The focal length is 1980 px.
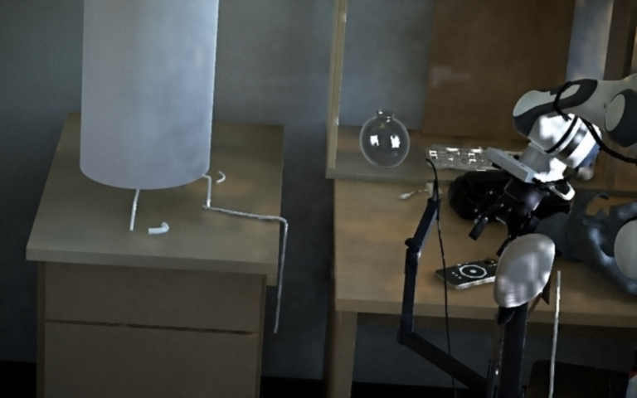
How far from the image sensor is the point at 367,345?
4854mm

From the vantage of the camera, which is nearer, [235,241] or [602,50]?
[235,241]

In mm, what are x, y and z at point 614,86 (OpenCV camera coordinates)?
(540, -205, 3620)

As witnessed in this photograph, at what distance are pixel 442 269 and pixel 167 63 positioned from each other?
683mm

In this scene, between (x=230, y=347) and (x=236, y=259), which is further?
(x=230, y=347)

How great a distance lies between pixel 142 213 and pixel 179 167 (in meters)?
0.134

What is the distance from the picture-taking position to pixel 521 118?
12.496ft

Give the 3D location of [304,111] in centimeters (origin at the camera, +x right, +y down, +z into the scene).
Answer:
(-3.2, -20.3, 459.6)

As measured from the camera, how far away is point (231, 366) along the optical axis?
422.1 centimetres

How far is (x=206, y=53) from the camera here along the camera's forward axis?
157.69 inches

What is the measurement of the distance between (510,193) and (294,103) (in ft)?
2.708

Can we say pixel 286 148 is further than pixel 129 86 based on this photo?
Yes

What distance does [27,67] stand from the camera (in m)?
4.551

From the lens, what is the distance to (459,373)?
3.363 meters

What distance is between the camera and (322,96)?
4.580 metres

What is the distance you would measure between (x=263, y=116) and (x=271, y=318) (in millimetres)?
532

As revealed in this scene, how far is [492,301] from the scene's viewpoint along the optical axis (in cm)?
385.6
